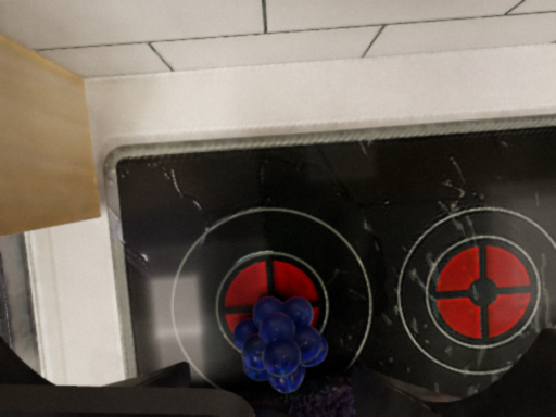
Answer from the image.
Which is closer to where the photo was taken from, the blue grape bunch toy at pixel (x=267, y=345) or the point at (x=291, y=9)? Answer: The point at (x=291, y=9)
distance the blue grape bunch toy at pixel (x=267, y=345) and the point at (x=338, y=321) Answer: 46 millimetres
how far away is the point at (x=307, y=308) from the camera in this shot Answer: 167 millimetres
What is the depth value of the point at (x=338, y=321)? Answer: 180 millimetres
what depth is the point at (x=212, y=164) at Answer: 173 millimetres
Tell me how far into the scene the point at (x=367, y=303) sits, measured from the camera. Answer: 179 millimetres
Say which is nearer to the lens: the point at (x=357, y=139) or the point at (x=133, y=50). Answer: The point at (x=133, y=50)
